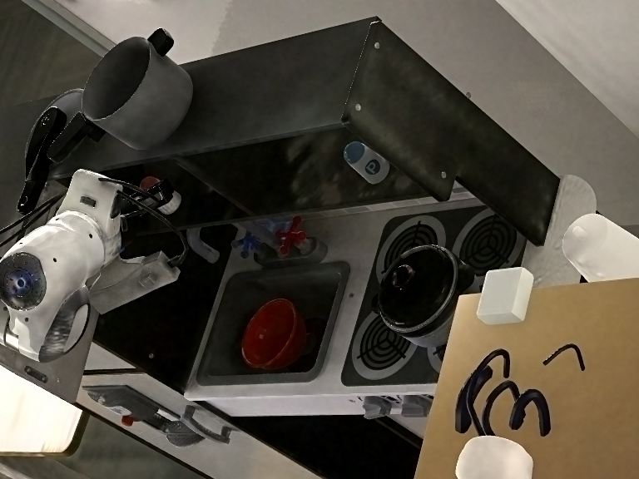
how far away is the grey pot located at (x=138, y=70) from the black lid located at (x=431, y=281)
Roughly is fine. Estimated: 0.5 metres.
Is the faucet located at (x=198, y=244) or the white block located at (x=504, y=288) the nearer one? The white block is nearer.
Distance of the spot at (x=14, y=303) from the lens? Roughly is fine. It's about 2.0 metres away.
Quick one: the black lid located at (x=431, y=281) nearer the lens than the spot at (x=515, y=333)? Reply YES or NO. NO
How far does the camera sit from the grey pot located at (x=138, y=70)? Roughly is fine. About 2.1 metres.
